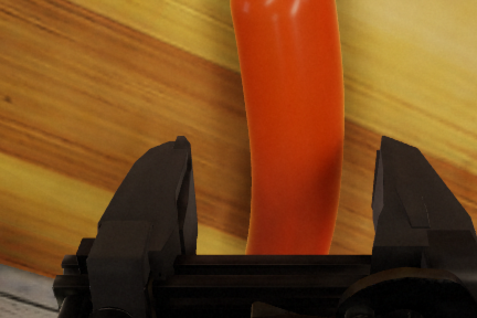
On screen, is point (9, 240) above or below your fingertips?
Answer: In the picture, point (9, 240) is below the fingertips.
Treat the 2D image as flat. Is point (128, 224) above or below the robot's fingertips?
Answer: In the 2D image, point (128, 224) is below the robot's fingertips.
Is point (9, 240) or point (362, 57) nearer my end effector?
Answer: Of point (362, 57) and point (9, 240), the fingertips are closer to point (362, 57).
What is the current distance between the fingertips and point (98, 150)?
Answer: Right now, point (98, 150) is 2.7 in from the gripper tips.
